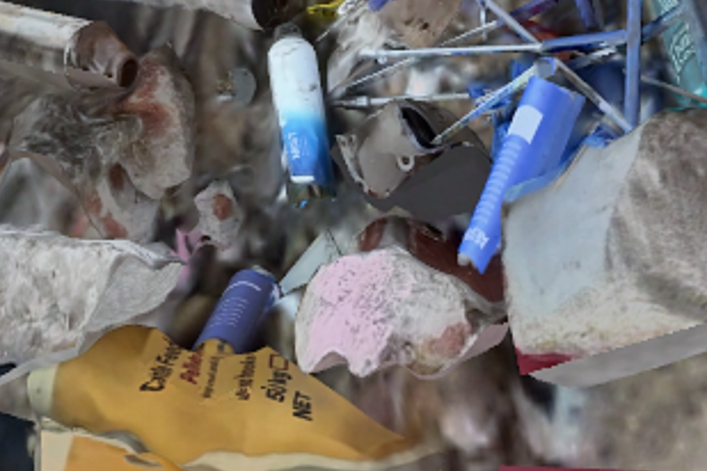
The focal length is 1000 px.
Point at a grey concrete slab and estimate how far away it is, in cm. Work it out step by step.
Pixel: (628, 225)
Edge pixels: (634, 128), (700, 353)
Size in pixels = sqrt((700 - 634)^2 + (353 - 128)^2) = 234 px
Physical size: about 21.8 cm
Distance from the camera = focal length * physical size / size in pixels = 1000 * 21.8 / 234 = 93.2 cm
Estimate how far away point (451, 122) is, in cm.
110.0
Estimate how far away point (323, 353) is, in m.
0.994
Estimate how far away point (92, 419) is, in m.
0.992
